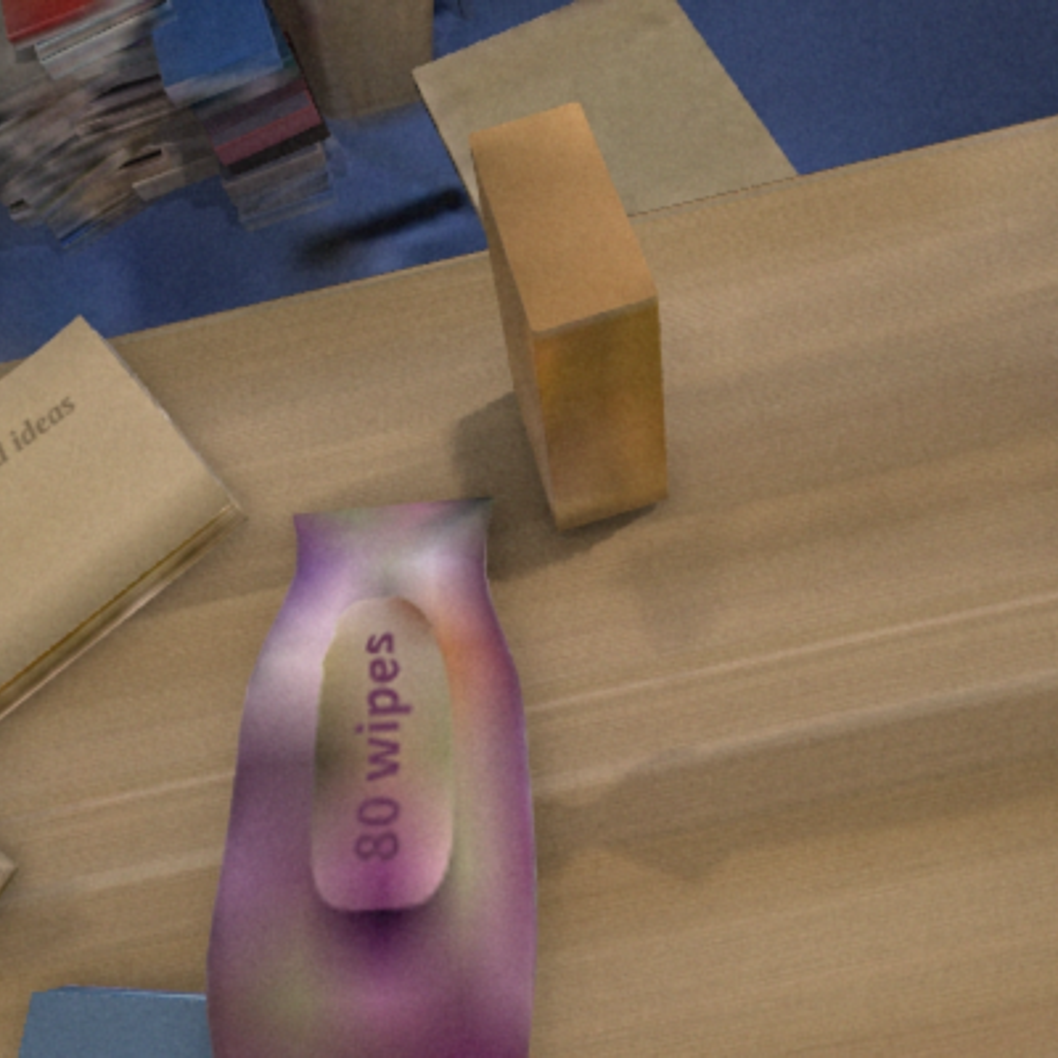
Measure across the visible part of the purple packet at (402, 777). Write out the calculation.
Real size ≈ 11.3 cm
Edges: (233, 777), (530, 777)
Apparent size = 530 − 233 = 297 px
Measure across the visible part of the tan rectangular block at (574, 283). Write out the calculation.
Real size ≈ 17.0 cm
Edges: (544, 111), (616, 512)
Apparent size = √((616 − 544)² + (512 − 111)²) = 407 px
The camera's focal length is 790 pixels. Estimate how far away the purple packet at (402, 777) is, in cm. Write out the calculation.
Depth = focal length × real size ÷ apparent size = 790 × 11.3 ÷ 297 = 30.1 cm
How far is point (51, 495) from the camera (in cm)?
39.5
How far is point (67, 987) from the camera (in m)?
0.33
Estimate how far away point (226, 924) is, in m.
0.28
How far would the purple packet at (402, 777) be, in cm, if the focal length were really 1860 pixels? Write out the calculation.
Depth = focal length × real size ÷ apparent size = 1860 × 11.3 ÷ 297 = 70.8 cm
